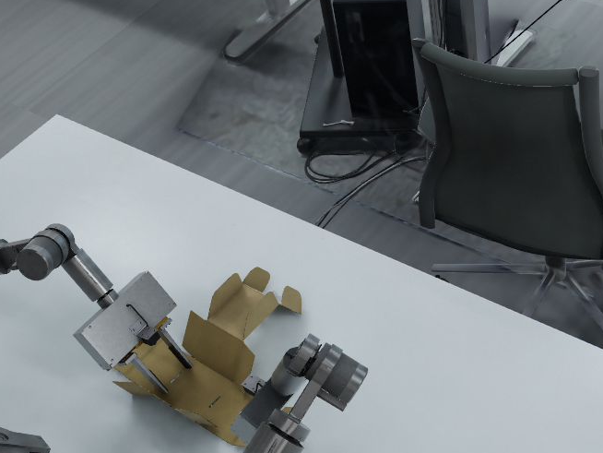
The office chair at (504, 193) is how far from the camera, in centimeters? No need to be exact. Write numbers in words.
Two hundred forty-five centimetres.
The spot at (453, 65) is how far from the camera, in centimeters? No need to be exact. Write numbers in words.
Two hundred twelve centimetres.
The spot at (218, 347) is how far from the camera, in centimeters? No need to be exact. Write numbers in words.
Two hundred three centimetres.
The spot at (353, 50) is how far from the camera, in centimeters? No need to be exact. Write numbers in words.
Three hundred thirty-seven centimetres.
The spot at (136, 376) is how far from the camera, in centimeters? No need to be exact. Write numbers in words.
Two hundred six centimetres.
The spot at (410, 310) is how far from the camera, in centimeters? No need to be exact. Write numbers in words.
Two hundred six centimetres.
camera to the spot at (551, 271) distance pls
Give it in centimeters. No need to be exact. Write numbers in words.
Two hundred eighty-seven centimetres.
